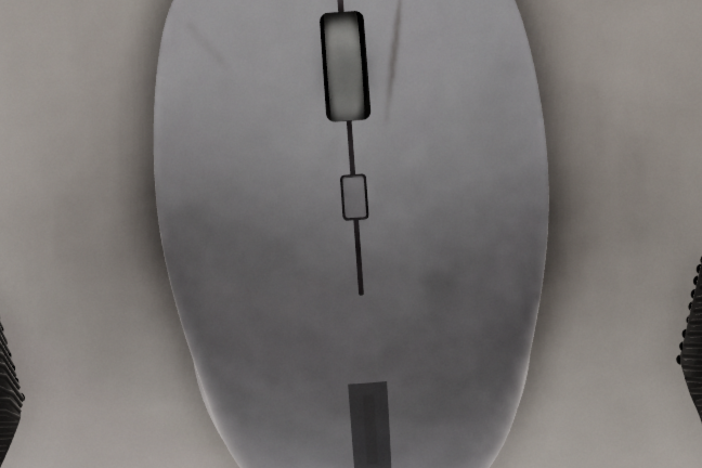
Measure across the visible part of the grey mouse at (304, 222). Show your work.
Real size ≈ 5.8 cm
Endpoints: (160, 234), (549, 204)
Size in pixels = √((549 - 160)² + (234 - 204)²) = 390 px
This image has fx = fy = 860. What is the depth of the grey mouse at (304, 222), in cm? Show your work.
Distance = focal length · real size / size in pixels = 860 · 5.8 / 390 = 12.8 cm
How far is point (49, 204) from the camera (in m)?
0.151
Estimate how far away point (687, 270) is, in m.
0.158
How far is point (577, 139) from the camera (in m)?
0.151
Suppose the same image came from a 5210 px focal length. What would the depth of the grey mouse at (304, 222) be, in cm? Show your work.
Distance = focal length · real size / size in pixels = 5210 · 5.8 / 390 = 77.5 cm
